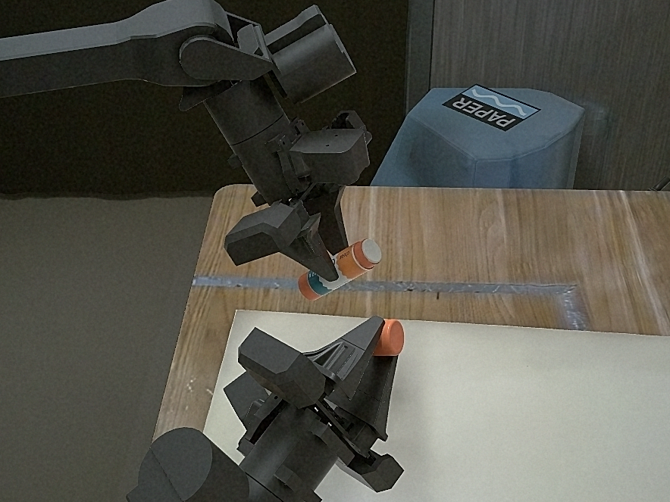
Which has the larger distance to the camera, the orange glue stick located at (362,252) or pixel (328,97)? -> Comparing the orange glue stick located at (362,252) with pixel (328,97), the object at greater depth is pixel (328,97).
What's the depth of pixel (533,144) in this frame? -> The camera is separated from pixel (533,144) by 92.4 in.
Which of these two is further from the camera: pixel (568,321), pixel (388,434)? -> As for pixel (568,321) and pixel (388,434), the farther away is pixel (568,321).
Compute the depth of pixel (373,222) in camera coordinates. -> The z-distance from the camera to pixel (373,222) is 50.8 in.
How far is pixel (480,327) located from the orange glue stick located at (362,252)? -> The actual distance between pixel (480,327) and the orange glue stick located at (362,252) is close to 11.2 in.
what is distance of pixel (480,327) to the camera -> Looking through the camera, pixel (480,327) is about 43.4 in away.
